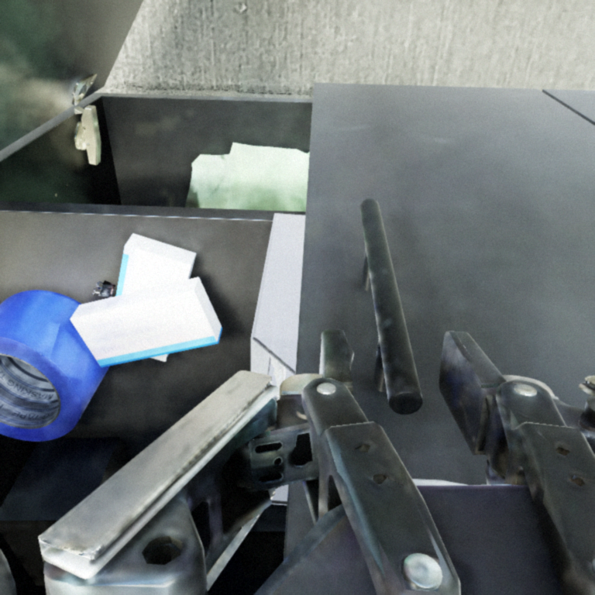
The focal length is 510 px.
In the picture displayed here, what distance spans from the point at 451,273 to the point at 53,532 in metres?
0.257

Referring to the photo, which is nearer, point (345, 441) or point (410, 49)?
point (345, 441)

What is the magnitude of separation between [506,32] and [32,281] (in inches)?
28.53

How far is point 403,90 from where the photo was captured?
0.682 metres

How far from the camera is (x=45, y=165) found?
57.1 cm

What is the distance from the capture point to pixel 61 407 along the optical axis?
0.427 m

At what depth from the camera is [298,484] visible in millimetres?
176

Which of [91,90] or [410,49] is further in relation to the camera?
[410,49]

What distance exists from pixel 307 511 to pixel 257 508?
0.054 metres

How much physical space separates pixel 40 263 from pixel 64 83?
238mm

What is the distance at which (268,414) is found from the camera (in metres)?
0.115

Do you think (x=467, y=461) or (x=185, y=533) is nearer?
(x=185, y=533)

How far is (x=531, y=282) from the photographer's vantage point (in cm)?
28.8

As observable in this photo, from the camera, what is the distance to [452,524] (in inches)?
3.34

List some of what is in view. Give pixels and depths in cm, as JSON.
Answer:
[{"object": "white staple box", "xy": [113, 338], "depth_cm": 42.7}]

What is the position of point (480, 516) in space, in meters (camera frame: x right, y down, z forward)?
(0.031, 0.037, 0.086)

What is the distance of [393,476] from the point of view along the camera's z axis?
0.085 m

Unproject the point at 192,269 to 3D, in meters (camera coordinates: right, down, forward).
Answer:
(-0.090, -0.024, 0.436)
